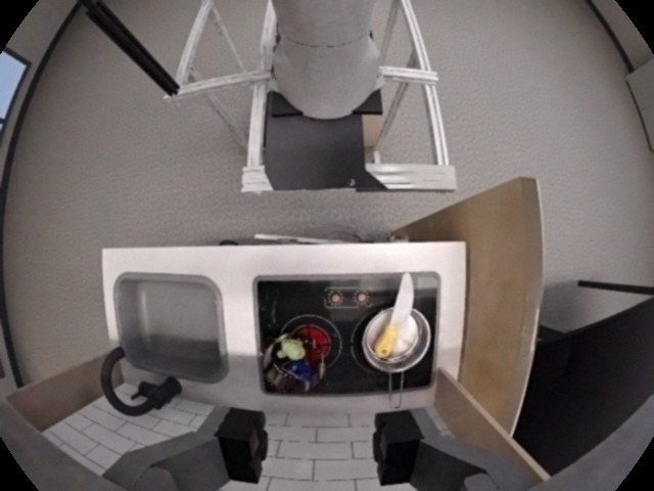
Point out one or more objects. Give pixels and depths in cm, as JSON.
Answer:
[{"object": "toy knife", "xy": [387, 342], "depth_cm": 33.8}, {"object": "blue lobed toy", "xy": [296, 368], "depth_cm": 32.6}, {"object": "silver metal pot", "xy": [404, 354], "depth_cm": 35.7}]

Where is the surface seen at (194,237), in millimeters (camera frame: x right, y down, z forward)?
(-591, -34, 1062)

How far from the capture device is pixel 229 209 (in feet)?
3.49

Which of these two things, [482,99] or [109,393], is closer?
[109,393]

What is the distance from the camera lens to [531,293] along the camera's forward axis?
0.23 metres

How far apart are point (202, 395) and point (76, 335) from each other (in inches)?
63.65

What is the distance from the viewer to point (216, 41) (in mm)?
1098

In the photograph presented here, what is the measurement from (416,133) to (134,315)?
1208 millimetres

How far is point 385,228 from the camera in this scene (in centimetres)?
104.7

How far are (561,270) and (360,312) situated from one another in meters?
1.41

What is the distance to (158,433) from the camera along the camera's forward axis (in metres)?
0.26

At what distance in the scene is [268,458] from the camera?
0.819ft

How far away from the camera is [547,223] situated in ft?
3.38

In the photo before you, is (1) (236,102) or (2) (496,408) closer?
(2) (496,408)

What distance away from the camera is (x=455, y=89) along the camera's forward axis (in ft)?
3.48

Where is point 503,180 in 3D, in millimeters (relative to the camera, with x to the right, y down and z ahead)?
(859, -316, 1043)

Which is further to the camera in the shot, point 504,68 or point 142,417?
point 504,68

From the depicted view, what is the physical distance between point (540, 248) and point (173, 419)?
0.56 metres
